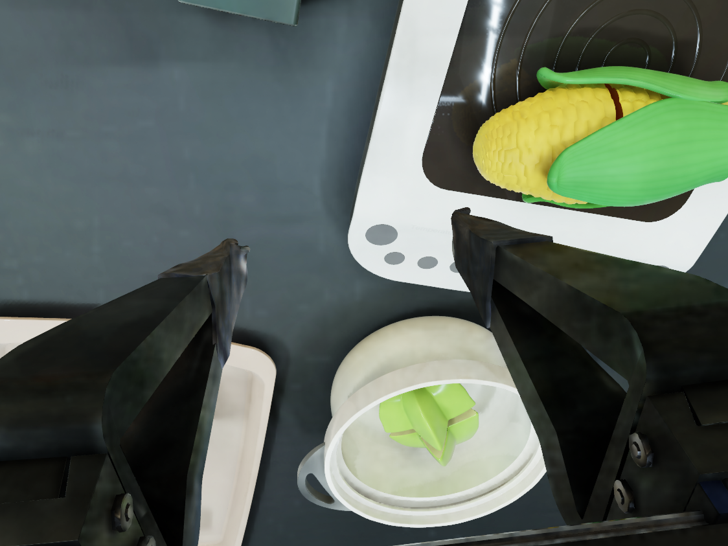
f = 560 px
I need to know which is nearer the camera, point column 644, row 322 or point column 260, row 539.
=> Should be point column 644, row 322.
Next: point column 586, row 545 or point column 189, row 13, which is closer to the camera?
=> Point column 586, row 545 is nearer the lens.
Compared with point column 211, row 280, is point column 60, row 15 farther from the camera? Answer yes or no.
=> Yes.
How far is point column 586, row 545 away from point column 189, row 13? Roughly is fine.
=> They're about 8 in apart.
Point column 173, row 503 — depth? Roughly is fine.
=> Estimated at 4 in.
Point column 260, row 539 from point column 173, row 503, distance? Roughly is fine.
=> Around 13 in.
